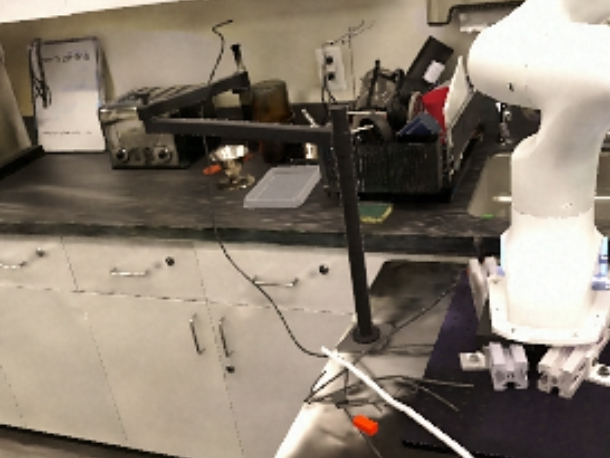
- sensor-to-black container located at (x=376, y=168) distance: 1.5 m
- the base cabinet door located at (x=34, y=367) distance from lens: 2.1 m
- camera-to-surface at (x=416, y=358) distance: 1.1 m
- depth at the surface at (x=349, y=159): 1.0 m
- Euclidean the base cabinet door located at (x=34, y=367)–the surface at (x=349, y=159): 1.5 m
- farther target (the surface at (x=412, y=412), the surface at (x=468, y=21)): The surface at (x=468, y=21)
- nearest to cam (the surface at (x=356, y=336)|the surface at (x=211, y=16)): The surface at (x=356, y=336)
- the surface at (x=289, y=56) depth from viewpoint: 2.0 m
